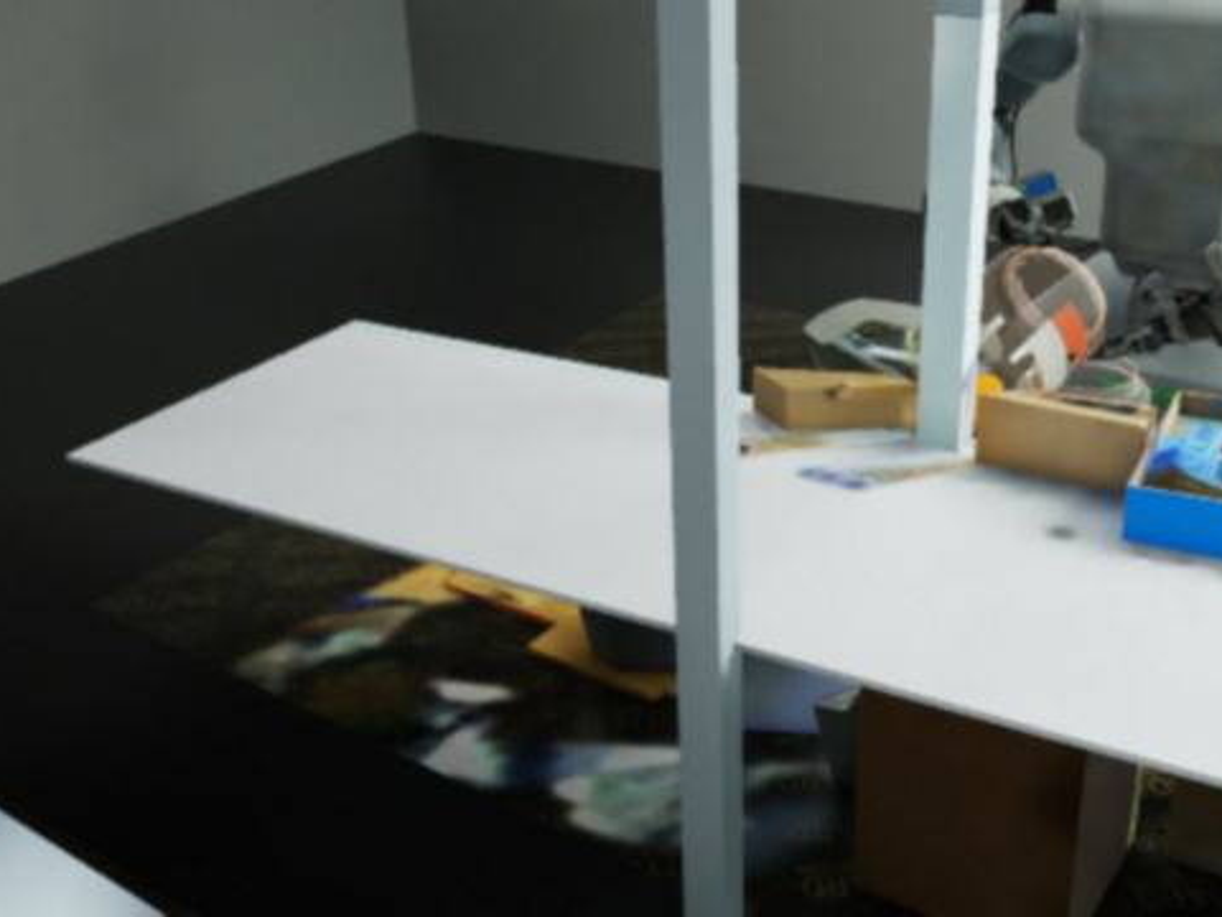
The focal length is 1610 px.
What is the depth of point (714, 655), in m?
1.49
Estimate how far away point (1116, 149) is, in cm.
223.6
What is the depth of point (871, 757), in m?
1.71
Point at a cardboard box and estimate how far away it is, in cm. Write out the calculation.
Position in the image: (1095, 459)
Edges: (1056, 478), (1069, 395)
Size in the image = sqrt((1069 - 1056)^2 + (478 - 395)^2) = 84 px
True size: about 9.1 cm
Depth = focal length * true size / size in the image = 1610 * 9.1 / 84 = 174.4 cm
